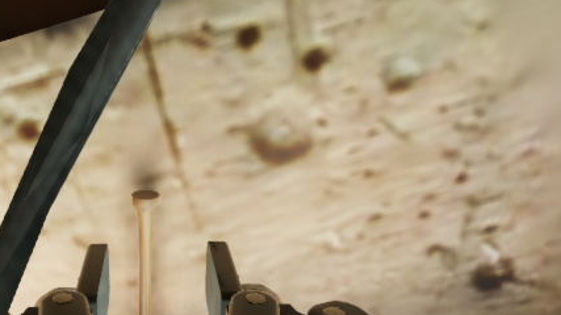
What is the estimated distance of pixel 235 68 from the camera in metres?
0.175

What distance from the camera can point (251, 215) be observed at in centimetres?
18.9

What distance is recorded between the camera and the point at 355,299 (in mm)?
208

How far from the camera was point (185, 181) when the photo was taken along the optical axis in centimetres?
17.9

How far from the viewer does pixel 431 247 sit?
20.9 cm

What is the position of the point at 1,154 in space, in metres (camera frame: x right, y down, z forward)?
(-0.095, -0.002, 0.160)

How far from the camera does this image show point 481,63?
0.642 feet

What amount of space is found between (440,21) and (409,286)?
3.77 inches

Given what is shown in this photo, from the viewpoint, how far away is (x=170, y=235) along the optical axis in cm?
18.3

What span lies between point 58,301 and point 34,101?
0.075 metres

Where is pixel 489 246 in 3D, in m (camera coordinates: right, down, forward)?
(0.074, 0.035, 0.215)

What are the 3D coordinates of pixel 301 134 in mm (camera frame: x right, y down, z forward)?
(5, -7, 186)

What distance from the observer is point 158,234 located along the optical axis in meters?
0.181

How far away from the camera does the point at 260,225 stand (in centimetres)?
19.0

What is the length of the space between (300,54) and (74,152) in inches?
5.03
